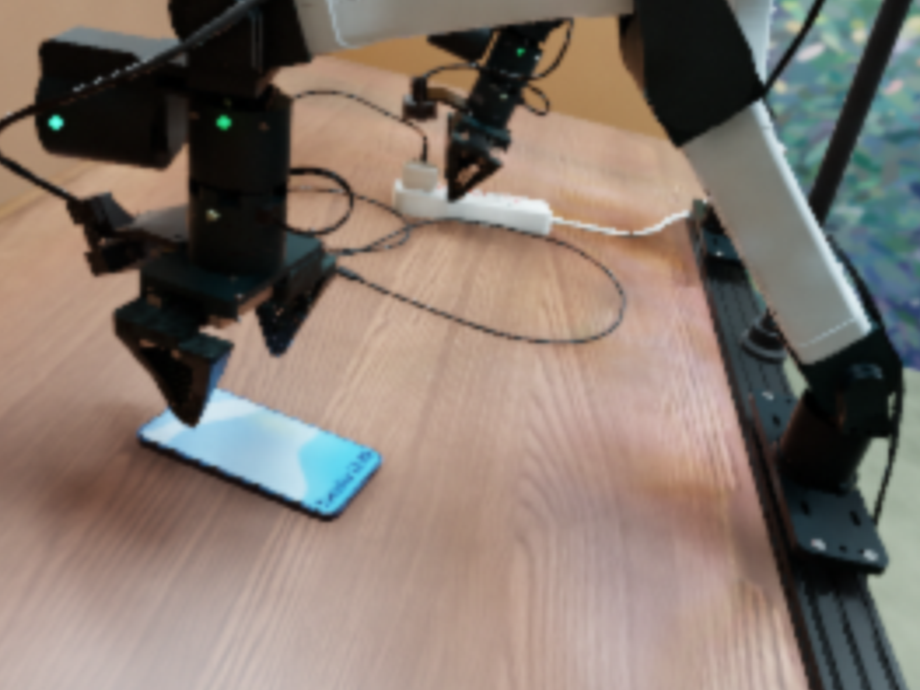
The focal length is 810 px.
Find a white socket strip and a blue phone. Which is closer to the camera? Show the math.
White socket strip: pixel (487, 208), depth ≈ 102.9 cm
Blue phone: pixel (253, 443), depth ≈ 58.8 cm
Depths: 58.8 < 102.9
Closer to the camera: blue phone
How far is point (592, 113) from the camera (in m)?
1.61
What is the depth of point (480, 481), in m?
0.62
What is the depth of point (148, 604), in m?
0.47
